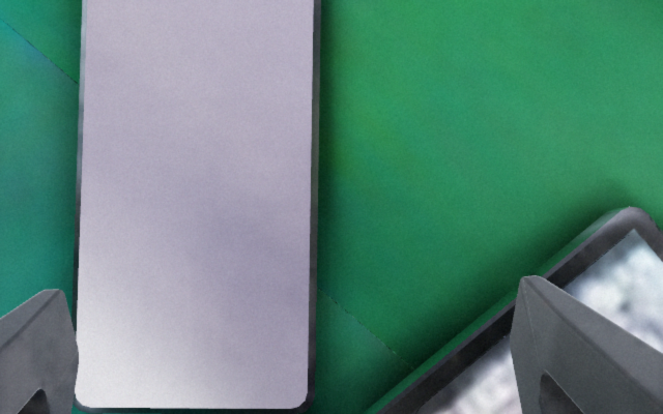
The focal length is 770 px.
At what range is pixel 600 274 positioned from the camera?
6.65 inches

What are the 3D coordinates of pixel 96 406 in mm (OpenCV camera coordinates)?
(-50, 42, 164)

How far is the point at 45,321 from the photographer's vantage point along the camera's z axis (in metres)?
0.103

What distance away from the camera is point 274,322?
166 millimetres

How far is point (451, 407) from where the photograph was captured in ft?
0.545

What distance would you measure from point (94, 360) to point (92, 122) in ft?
0.168

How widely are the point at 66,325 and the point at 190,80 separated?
2.83 inches

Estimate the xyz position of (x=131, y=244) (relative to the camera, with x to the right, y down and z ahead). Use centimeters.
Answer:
(-4.3, 0.8, 16.6)

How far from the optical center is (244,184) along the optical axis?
16.7cm

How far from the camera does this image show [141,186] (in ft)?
0.547

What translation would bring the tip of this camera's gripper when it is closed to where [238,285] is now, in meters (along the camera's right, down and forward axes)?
(-0.015, 0.000, 0.049)

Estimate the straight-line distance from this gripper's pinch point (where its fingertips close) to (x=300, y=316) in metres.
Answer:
0.049

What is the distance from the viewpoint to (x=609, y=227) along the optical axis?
170mm

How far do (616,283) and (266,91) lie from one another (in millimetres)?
88

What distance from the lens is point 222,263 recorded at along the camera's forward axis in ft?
0.545

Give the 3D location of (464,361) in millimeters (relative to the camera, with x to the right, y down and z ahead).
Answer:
(29, 34, 167)

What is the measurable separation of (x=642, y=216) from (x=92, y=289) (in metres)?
0.121

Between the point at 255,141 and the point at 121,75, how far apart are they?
0.107 feet

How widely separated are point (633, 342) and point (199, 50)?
11.4cm

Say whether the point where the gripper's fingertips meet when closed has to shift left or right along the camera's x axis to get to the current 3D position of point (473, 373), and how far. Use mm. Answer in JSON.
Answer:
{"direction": "right", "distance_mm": 36}

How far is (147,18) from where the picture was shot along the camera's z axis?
0.554ft

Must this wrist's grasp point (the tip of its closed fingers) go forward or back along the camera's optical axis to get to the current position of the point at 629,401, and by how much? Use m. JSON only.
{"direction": "back", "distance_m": 0.038}
